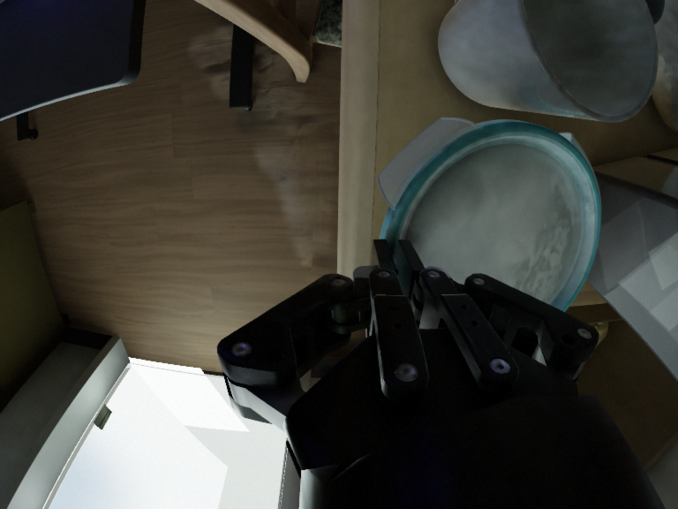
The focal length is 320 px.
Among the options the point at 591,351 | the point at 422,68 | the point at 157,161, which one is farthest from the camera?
the point at 157,161

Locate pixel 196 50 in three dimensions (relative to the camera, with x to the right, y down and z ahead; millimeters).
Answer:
(-451, -643, 811)

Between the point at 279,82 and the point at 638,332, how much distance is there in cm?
99.8

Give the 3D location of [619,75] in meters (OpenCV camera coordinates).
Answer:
(0.146, -0.093, 0.104)

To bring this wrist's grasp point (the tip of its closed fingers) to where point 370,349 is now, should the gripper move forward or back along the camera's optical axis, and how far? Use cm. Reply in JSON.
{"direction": "back", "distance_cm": 8.1}

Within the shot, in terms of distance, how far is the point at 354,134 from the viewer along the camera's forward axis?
0.21m

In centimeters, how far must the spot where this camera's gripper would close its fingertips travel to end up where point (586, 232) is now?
14.5

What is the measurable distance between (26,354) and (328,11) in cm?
165.2

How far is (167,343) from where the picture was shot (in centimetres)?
127.0

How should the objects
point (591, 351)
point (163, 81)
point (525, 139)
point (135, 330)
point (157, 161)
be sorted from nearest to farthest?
point (591, 351) < point (525, 139) < point (163, 81) < point (157, 161) < point (135, 330)

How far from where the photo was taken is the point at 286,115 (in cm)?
91.1

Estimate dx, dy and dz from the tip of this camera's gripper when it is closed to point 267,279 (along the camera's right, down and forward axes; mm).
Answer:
(-285, 89, 966)

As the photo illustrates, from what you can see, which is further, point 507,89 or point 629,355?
point 629,355

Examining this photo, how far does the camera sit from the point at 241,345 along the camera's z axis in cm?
8.6

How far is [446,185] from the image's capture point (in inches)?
6.42

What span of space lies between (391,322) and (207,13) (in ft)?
3.65

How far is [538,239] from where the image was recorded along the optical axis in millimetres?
180

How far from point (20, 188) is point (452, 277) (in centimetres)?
175.4

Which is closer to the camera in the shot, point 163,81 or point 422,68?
point 422,68

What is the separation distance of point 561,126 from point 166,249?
121.1 centimetres

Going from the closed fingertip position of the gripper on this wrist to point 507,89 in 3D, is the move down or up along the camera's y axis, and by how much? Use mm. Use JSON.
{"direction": "up", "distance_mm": 81}

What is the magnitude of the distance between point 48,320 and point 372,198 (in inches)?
65.12

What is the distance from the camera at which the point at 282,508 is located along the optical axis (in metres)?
0.67

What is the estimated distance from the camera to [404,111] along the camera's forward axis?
207 millimetres

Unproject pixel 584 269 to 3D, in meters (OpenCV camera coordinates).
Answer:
(0.174, 0.010, 0.182)

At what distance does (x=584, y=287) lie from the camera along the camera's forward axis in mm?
269

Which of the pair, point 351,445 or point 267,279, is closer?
point 351,445
